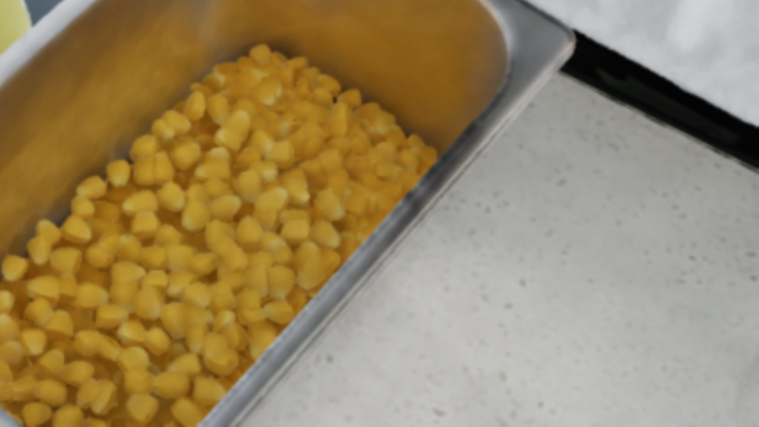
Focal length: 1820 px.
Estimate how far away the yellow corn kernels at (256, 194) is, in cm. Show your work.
Physical size ≈ 4.2 cm
Edge pixels: (210, 216), (303, 174)
Size in pixels = √((303 - 210)² + (216 - 174)²) = 102 px
Depth = focal length · physical size / size in pixels = 1820 · 4.2 / 102 = 74.9 cm
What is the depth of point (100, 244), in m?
0.698
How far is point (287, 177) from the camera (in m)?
0.723
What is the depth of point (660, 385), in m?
0.702
